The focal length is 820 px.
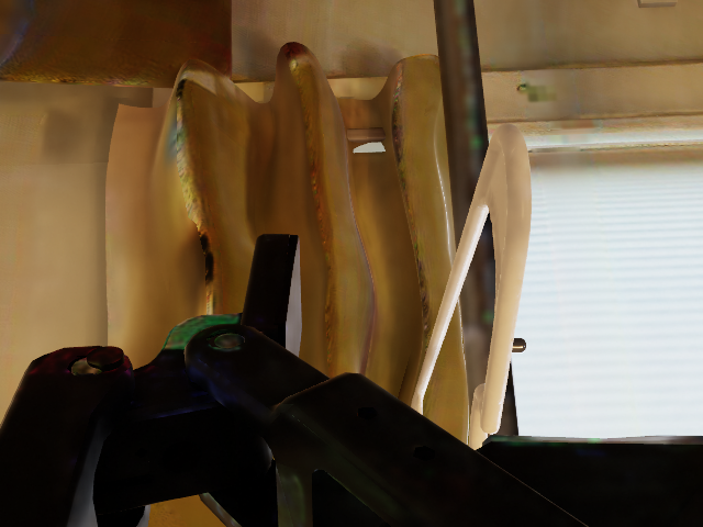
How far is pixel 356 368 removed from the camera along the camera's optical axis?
3.719 ft

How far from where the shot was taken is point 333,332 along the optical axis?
110.4cm

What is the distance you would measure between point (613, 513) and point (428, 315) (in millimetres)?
1057

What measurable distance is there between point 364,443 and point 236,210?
1.212 m

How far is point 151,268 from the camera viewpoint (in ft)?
4.282

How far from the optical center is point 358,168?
1.451 meters

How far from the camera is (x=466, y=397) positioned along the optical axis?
1124mm

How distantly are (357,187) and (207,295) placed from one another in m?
0.419

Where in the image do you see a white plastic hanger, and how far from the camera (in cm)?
(511,179), 22.4 cm

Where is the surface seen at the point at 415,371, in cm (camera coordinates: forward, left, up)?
(120.3, -9.5, -16.0)

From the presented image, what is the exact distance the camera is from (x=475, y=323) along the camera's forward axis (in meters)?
0.410

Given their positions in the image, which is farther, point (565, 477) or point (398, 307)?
point (398, 307)

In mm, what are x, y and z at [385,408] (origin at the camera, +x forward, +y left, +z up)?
(93, -4, -17)

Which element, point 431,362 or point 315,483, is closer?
point 315,483

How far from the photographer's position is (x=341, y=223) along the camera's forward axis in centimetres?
117.9

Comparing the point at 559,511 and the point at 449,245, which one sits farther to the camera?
the point at 449,245

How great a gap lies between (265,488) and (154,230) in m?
1.231

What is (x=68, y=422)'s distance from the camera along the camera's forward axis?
99 mm
